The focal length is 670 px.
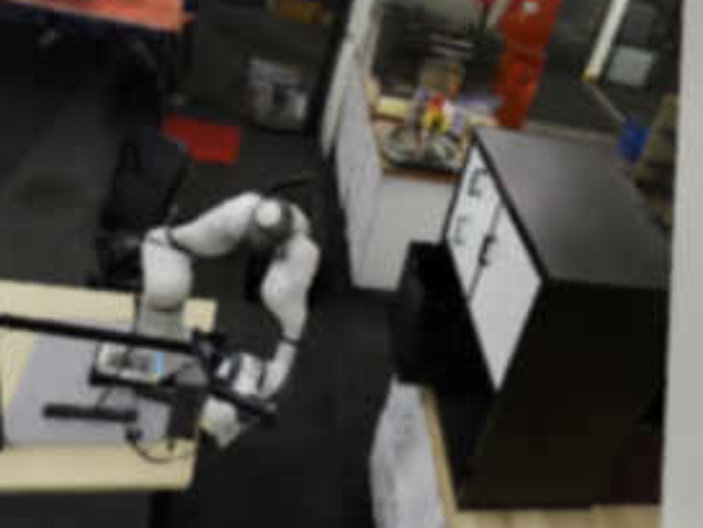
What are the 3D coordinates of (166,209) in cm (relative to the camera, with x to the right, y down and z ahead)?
(-71.3, -22.9, 287.4)

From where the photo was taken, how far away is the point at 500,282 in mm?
1630

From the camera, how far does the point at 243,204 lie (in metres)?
1.82

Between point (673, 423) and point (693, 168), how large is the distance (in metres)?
0.37

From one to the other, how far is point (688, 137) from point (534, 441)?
950 millimetres

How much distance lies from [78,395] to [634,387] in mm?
1475

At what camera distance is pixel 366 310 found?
12.396 ft

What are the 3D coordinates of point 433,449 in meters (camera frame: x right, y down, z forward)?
(0.251, 0.523, 1.955)

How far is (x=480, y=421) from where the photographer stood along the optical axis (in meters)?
2.00

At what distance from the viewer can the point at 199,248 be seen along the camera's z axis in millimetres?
1842

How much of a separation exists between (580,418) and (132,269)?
1992 mm

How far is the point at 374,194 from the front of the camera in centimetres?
350.4

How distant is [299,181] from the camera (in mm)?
2364

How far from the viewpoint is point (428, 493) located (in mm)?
1947

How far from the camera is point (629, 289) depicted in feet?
4.51

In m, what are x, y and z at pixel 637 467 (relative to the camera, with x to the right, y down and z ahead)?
(0.785, 0.552, 1.774)
